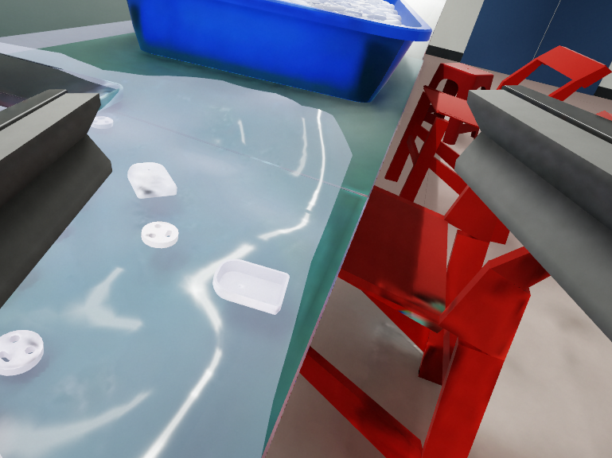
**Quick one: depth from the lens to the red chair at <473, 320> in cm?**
74.8 centimeters

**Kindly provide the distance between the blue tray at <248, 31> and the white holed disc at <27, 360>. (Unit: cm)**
42.3 centimeters

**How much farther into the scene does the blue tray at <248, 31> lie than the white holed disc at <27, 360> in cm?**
32.5 centimeters

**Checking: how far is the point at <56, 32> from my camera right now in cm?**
52.2 centimeters

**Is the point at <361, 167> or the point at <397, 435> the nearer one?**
The point at <361, 167>

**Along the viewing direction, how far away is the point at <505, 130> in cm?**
8.6 centimeters

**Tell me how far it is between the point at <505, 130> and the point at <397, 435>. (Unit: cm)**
92.6 centimeters

